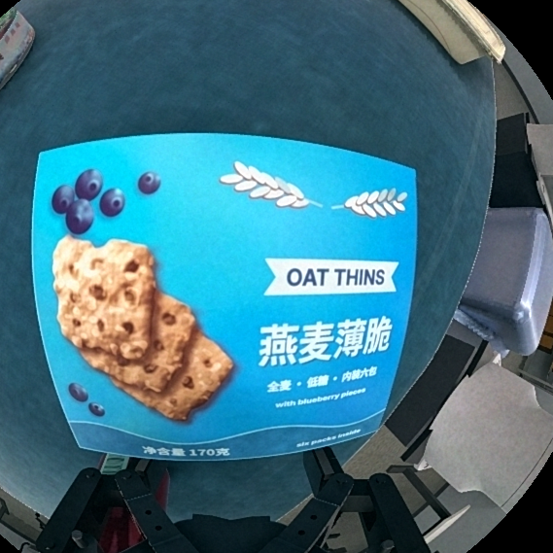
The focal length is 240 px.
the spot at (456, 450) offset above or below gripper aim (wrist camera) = down: 8 centimeters
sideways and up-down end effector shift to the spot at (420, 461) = right: 23 centimeters and down: 12 centimeters
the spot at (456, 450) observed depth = 14 centimeters
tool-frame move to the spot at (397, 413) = right: 20 centimeters, down: 6 centimeters and forward: 10 centimeters
